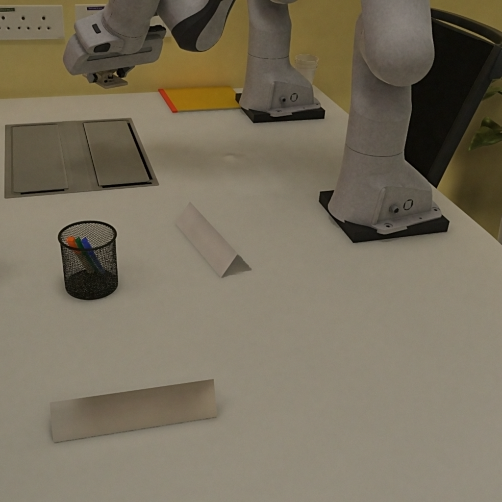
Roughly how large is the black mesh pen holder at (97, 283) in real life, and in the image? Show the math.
Physical span ≈ 12.8 cm
Edges: (86, 220), (88, 299)
Span in pixels = √((88 - 86)² + (299 - 220)²) = 79 px
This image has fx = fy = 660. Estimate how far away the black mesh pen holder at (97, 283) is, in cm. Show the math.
Depth = focal length · physical span / span in pixels = 660 · 12.8 / 79 = 106.9 cm
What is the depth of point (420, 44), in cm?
102.0
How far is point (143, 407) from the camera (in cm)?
82.3
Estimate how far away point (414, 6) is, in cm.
103.4
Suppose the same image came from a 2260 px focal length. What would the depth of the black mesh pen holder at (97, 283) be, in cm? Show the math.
Depth = focal length · physical span / span in pixels = 2260 · 12.8 / 79 = 366.2 cm
